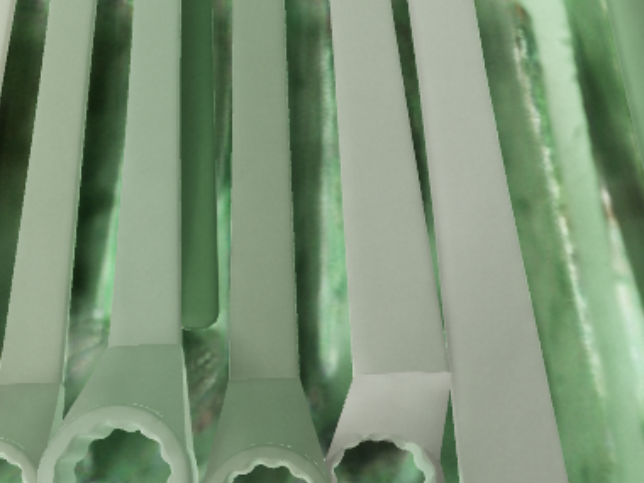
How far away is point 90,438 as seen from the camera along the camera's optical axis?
17.8 centimetres

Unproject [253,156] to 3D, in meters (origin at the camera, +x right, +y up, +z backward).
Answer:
(-0.019, 0.024, -0.214)

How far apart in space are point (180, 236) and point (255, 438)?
60 mm

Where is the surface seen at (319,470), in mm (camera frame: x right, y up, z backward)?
(-1, -50, -169)

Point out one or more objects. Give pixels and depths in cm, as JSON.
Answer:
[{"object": "ring spanner", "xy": [485, 412], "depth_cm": 16.9}]

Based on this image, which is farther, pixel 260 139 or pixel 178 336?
pixel 260 139

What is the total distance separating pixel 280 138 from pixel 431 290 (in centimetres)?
6.5

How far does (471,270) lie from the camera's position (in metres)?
0.186

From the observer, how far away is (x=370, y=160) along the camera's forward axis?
0.202m

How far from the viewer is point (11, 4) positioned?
0.236 meters

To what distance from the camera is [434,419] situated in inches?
6.99

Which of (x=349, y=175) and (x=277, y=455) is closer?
(x=277, y=455)

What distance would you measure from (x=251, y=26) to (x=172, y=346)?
0.330 feet

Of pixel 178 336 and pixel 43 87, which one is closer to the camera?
pixel 178 336

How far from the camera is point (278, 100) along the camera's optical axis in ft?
0.725

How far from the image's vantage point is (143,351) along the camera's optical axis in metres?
0.191

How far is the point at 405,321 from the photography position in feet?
0.588

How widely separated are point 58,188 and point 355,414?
4.00 inches
